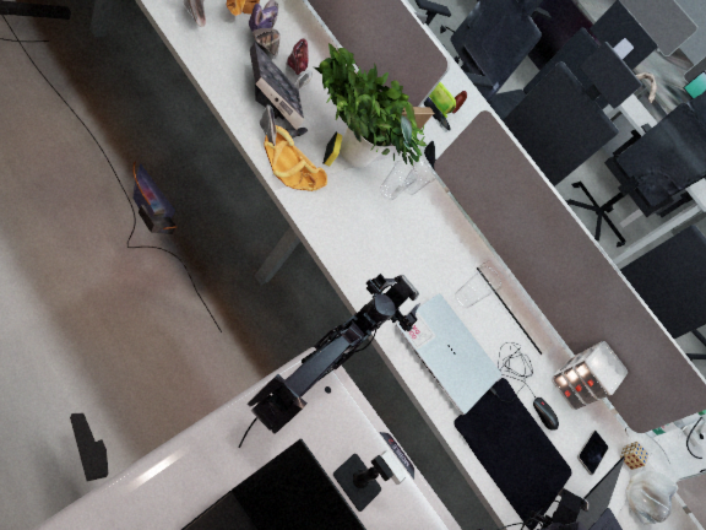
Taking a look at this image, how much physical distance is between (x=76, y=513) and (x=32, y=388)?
2.968ft

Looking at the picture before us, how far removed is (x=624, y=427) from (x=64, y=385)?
6.178ft

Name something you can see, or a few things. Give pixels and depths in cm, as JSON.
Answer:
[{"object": "plant", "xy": [373, 129], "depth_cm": 174.9}, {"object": "orange cloth", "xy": [311, 179], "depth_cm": 177.9}, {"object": "silver laptop", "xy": [461, 376], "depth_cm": 165.3}]

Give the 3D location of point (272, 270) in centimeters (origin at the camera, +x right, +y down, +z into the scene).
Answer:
(-32.5, 2.3, 233.7)

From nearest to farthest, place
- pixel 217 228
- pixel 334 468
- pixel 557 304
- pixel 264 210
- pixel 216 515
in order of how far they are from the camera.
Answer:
pixel 216 515
pixel 334 468
pixel 557 304
pixel 217 228
pixel 264 210

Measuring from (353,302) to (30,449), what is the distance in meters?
1.049

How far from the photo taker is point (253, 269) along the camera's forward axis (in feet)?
8.015

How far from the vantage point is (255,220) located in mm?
2586

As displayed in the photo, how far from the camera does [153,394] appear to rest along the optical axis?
198.4 centimetres

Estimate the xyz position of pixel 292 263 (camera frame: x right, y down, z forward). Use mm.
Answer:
(-269, -8, 2561)

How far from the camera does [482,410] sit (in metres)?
1.649

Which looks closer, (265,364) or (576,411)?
(576,411)

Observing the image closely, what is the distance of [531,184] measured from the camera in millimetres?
1874

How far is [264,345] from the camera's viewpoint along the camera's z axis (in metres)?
2.280

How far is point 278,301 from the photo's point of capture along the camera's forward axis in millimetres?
2422

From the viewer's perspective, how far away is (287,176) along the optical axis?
173.4 cm

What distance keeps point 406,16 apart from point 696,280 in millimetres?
1828

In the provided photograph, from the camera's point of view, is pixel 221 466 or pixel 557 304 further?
pixel 557 304
